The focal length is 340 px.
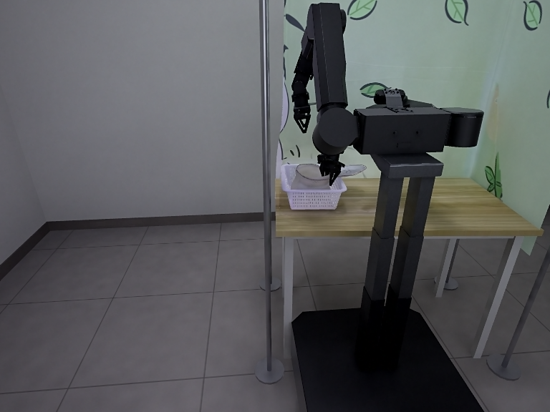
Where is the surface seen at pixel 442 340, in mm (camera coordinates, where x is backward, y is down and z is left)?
(-1774, 694, -860)

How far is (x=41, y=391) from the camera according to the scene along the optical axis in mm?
1530

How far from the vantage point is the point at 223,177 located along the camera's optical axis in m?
2.76

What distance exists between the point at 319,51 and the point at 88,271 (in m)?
2.09

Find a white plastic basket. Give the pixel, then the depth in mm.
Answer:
(285,183), 1478 mm

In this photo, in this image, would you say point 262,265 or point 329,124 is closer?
point 329,124

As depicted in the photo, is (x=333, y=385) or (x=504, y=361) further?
(x=504, y=361)

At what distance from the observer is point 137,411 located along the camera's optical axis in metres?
1.45

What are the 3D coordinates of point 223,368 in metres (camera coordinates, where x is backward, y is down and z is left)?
(-1.631, 0.770, 0.242)

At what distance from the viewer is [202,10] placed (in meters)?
2.24

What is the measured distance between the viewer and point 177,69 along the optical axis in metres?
2.38

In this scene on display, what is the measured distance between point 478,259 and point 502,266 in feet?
3.55

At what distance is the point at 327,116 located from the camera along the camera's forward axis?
102.0 centimetres

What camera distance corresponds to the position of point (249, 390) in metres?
1.53

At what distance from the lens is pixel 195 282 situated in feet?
7.26

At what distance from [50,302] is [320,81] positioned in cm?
201.5

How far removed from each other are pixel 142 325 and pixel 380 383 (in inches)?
49.65

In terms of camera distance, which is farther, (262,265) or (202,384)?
(262,265)
